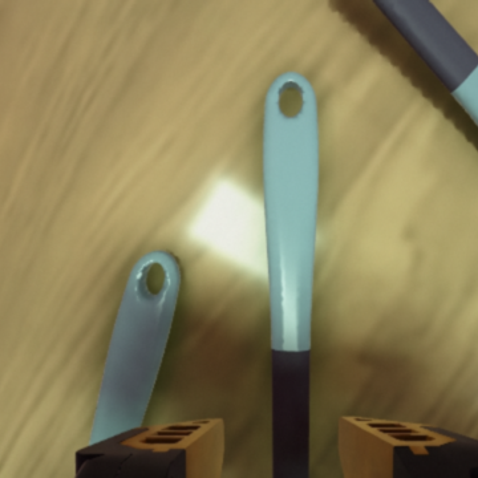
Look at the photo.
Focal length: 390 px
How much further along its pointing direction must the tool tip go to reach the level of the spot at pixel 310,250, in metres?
Roughly 0.007 m ahead of the tips.
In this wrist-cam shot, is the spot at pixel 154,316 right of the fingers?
No.
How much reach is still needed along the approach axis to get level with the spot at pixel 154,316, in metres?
It's 0.014 m.
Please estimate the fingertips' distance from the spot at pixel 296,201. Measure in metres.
Something like 0.093 m.
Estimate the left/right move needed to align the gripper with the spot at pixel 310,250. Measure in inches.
My estimate is 0.4 in right.
